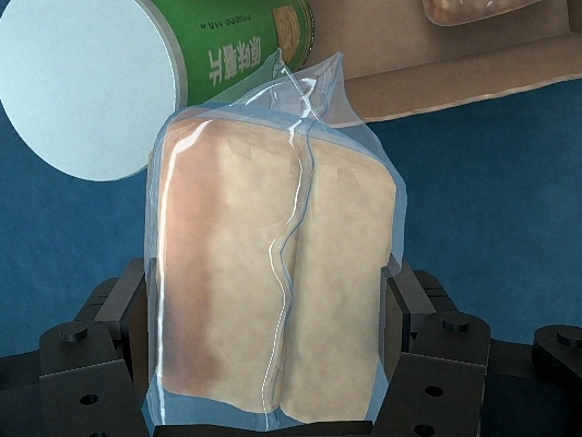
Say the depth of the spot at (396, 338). 127 mm
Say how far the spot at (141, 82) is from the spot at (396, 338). 137 mm
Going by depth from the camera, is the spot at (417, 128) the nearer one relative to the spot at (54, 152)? no
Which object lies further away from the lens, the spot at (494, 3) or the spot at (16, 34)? the spot at (494, 3)
